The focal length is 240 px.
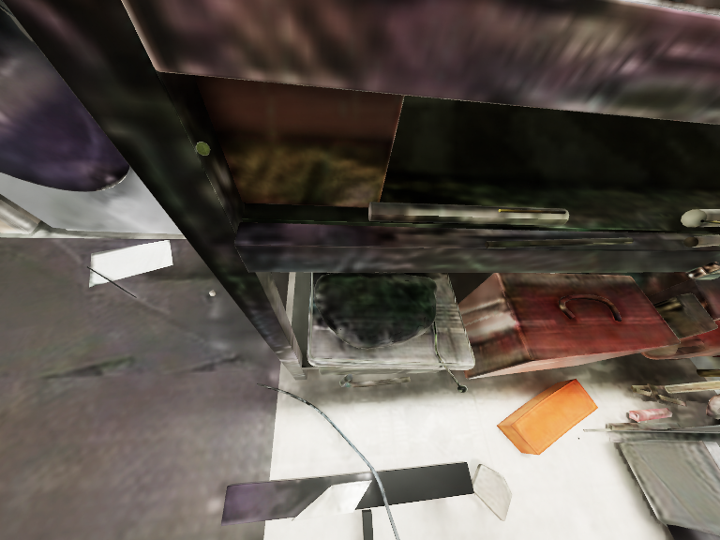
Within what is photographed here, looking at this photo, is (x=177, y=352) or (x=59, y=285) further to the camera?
(x=59, y=285)

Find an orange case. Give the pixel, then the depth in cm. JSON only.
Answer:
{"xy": [532, 438], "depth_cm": 73.5}

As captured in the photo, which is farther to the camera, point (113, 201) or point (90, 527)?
point (113, 201)

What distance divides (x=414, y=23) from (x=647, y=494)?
1302 millimetres

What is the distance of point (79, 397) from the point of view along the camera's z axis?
74.8cm

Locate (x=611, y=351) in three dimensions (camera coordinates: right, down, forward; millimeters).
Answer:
(522, 168, 506)

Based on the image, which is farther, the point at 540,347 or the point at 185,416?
the point at 185,416

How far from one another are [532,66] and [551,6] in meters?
0.018

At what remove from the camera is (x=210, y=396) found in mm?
782

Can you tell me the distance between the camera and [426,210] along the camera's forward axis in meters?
0.202

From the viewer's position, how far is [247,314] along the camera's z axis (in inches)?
12.88

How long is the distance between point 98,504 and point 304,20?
1.094 metres

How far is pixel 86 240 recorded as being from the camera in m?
1.053

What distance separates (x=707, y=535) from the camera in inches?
23.76

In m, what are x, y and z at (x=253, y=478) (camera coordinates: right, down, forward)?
(-0.298, 0.584, 0.684)

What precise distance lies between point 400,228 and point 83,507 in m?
1.063

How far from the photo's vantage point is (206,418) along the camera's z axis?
74.9cm

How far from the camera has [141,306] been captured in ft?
3.018
